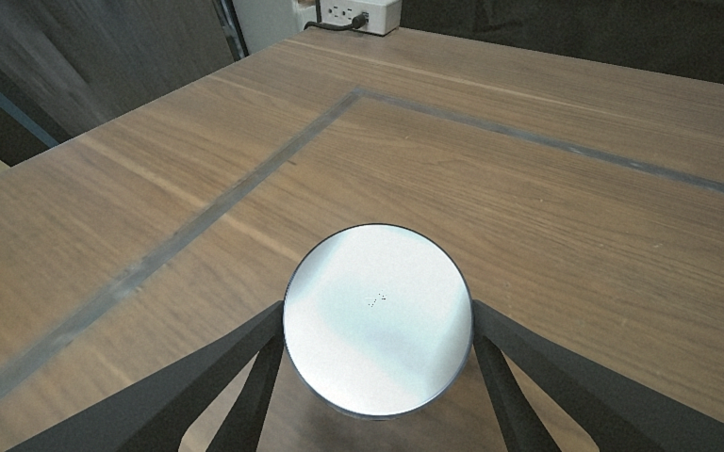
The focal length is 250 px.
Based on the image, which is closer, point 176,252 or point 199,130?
point 176,252

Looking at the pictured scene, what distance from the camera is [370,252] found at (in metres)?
0.121

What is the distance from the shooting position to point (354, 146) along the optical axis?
261 millimetres

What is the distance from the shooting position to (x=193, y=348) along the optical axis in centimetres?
14.6

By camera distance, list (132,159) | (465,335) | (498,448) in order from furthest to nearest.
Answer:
1. (132,159)
2. (498,448)
3. (465,335)

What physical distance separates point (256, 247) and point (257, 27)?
5.899 ft

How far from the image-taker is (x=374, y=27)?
1.473ft

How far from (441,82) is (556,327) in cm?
33.1

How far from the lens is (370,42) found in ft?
1.440

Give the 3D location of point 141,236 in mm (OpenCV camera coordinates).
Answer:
(-173, 9, 193)

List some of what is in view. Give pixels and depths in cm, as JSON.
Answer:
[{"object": "round white lid", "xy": [393, 301], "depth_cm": 10.6}]

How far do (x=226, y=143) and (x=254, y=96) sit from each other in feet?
0.335

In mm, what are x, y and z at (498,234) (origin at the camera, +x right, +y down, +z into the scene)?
(108, 7, 194)

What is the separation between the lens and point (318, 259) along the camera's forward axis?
0.120 m

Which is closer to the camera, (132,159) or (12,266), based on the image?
(12,266)

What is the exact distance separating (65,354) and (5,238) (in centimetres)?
13.2

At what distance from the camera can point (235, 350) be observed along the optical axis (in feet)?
0.237

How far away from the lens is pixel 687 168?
0.794 feet
